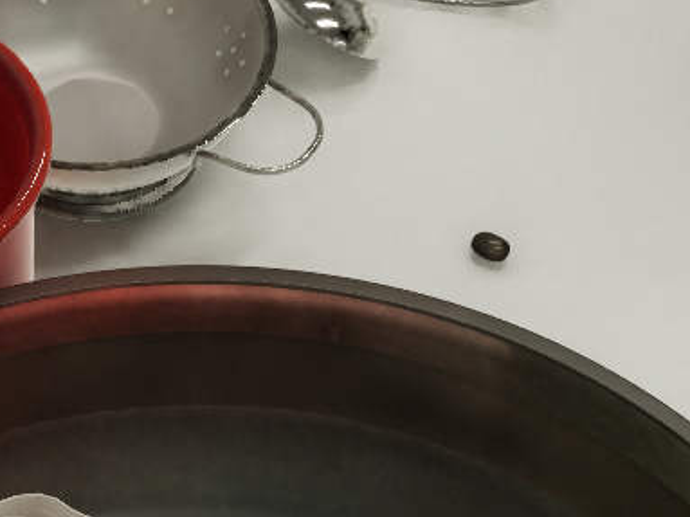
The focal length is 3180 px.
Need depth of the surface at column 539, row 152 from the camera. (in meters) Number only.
0.871
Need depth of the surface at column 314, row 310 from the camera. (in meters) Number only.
0.760
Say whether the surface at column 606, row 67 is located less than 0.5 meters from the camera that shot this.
Nope.
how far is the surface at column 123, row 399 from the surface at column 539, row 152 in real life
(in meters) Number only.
0.160
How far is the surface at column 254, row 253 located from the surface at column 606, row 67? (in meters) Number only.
0.123
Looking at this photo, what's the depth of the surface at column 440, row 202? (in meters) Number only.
0.857
